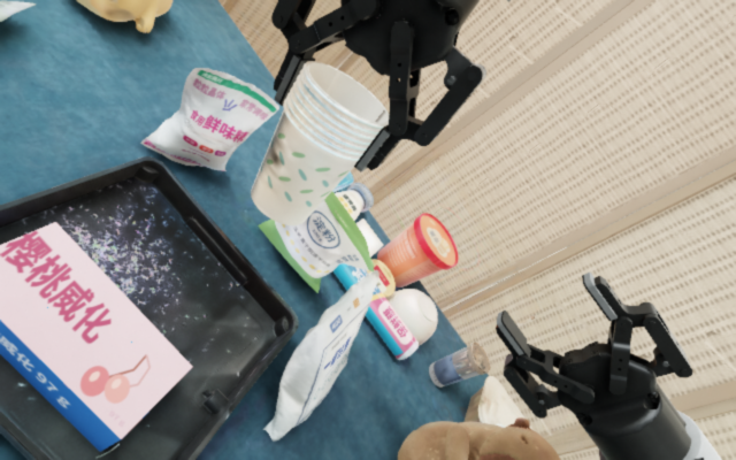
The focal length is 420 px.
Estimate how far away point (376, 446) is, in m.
0.577
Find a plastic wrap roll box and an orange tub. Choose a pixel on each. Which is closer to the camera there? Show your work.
Plastic wrap roll box: at (377, 317), depth ≈ 67.4 cm
Orange tub: at (404, 245), depth ≈ 76.5 cm
Depths: 67.4 < 76.5
Answer: plastic wrap roll box
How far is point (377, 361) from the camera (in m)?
0.667
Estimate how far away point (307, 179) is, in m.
0.304
